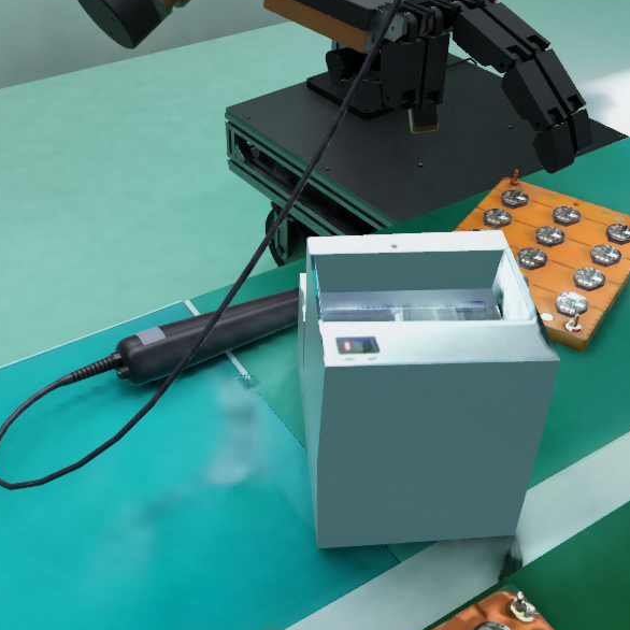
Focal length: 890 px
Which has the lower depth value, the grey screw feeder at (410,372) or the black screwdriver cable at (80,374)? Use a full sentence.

Between the grey screw feeder at (410,372) and the black screwdriver cable at (80,374), the one more in the foreground is the grey screw feeder.

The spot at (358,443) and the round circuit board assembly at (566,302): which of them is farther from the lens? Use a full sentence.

In terms of distance to the camera, between the spot at (358,443) and the round circuit board assembly at (566,302) the larger belongs to the round circuit board assembly at (566,302).

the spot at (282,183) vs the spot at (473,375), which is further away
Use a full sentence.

Of the spot at (282,183) and the spot at (473,375), the one farther from the camera is the spot at (282,183).

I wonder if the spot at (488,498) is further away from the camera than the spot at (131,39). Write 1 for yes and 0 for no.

0

